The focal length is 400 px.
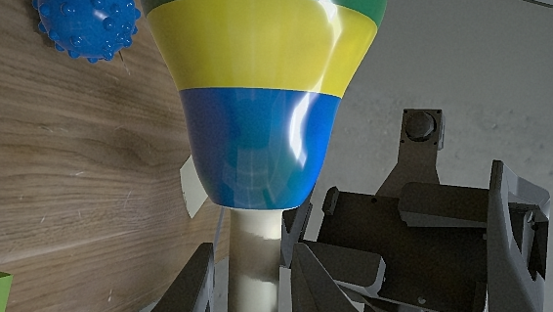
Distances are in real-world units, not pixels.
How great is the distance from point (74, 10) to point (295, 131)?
0.668 ft

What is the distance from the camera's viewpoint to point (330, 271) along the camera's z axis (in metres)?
0.231

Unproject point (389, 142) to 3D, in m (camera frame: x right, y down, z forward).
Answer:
(0.248, -0.029, 0.898)

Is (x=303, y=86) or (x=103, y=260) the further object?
(x=103, y=260)

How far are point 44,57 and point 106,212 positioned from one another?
15.8 cm

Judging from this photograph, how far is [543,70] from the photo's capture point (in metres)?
0.855

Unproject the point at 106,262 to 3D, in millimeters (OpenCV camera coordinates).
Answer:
(-167, 105, 387)

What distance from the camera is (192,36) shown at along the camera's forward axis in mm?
82

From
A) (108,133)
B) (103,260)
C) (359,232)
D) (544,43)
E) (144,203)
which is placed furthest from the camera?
(544,43)

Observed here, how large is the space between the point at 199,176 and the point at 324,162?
2.727 feet

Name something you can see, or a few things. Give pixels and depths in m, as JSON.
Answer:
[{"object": "blue spiky ball", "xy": [70, 11], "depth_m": 0.231}]

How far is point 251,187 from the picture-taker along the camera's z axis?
0.090m

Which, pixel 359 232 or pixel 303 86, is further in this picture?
pixel 359 232

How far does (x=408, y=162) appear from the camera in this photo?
0.918ft

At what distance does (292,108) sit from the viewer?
86 mm

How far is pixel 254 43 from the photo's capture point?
0.079 meters

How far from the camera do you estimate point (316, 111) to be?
90mm

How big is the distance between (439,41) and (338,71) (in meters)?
0.903
